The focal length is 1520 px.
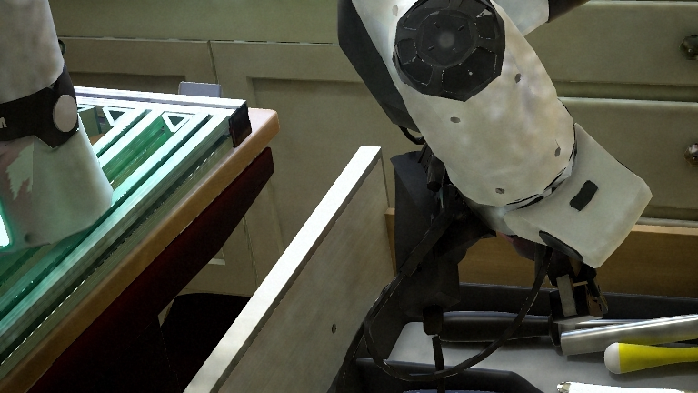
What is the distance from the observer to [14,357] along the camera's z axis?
129.5cm

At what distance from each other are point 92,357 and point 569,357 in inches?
17.07

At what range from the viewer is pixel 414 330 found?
54.47 inches

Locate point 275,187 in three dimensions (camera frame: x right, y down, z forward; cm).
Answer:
(-10.3, -1.2, 213.4)

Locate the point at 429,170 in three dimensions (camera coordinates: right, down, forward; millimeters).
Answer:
(55, -18, 1043)

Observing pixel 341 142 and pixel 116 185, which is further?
pixel 341 142

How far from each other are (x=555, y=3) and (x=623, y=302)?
1.395 ft

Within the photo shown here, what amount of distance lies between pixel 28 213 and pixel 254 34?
0.70m

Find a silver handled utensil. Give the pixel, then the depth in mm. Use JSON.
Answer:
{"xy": [575, 339], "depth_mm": 1304}

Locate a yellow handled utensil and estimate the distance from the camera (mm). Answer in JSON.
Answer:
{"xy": [616, 361], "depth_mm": 1273}

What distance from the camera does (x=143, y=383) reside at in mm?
1501

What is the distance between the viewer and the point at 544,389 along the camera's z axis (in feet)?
4.21

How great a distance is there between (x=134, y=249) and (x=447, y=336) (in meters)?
0.31

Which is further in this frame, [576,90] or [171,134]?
[576,90]

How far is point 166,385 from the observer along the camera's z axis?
1535 mm

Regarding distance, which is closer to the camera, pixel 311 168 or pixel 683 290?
pixel 683 290

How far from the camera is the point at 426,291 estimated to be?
101.7cm

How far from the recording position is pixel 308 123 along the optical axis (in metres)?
2.06

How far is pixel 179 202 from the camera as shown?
1.51 meters
